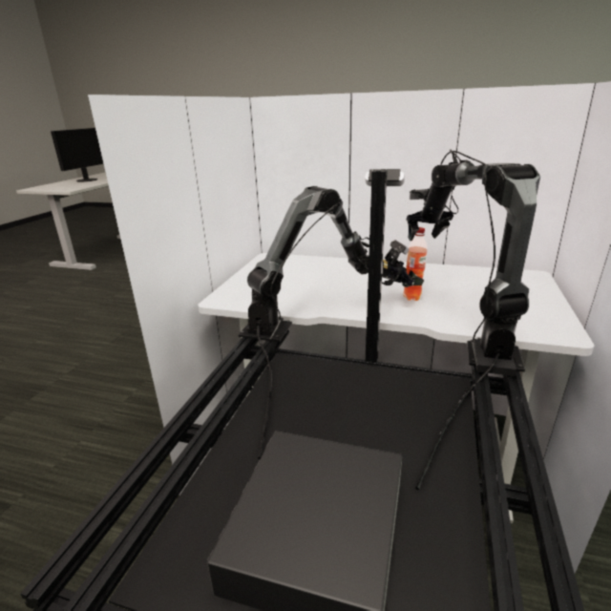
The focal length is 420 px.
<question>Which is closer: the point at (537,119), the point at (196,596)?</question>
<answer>I'd say the point at (196,596).</answer>
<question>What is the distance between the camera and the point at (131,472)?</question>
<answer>Close to 75.9cm.</answer>
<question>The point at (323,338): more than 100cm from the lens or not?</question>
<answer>yes</answer>
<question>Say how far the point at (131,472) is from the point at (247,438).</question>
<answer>It's about 22.1cm.</answer>
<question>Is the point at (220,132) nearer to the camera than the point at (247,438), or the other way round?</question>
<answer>The point at (247,438) is closer.</answer>
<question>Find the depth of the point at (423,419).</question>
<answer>Around 89.7cm.</answer>
